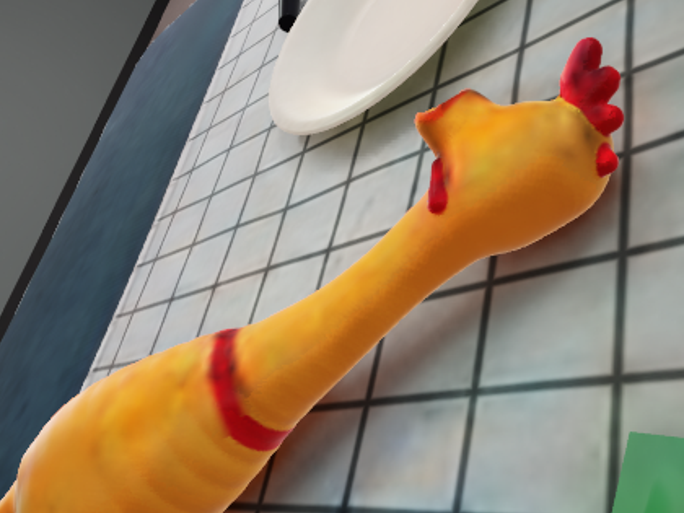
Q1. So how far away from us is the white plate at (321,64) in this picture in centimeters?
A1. roughly 40.7 cm

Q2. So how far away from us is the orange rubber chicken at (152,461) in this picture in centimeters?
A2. roughly 22.9 cm

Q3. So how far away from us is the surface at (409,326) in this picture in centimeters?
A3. roughly 24.7 cm

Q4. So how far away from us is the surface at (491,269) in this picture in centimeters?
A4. roughly 23.1 cm

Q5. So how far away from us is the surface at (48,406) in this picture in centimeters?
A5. roughly 47.7 cm

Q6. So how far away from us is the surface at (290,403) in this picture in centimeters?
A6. roughly 23.0 cm

